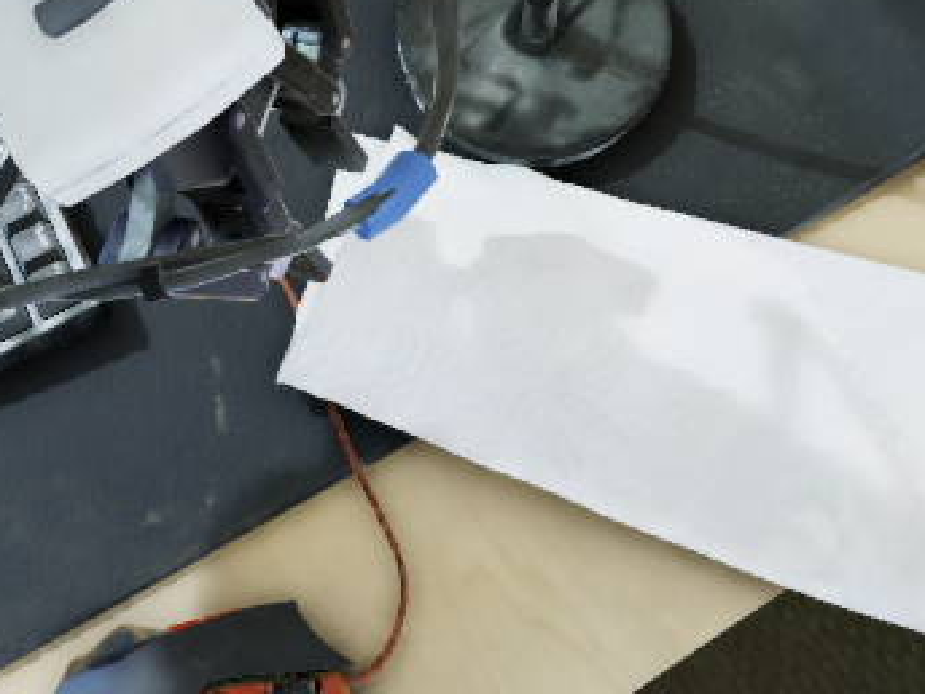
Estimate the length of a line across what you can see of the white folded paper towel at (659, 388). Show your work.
Real size ≈ 13.7 cm
Edge pixels: (616, 521), (713, 223)
Size in the image = √((713 − 616)² + (521 − 223)²) = 313 px
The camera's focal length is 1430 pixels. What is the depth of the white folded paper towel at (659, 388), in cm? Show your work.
Distance = focal length × real size / size in the image = 1430 × 13.7 / 313 = 62.6 cm
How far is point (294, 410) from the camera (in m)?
0.604
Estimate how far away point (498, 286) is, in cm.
58.1
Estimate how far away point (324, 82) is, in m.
0.478
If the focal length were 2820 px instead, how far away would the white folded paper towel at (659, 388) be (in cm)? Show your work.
Distance = focal length × real size / size in the image = 2820 × 13.7 / 313 = 123.4 cm
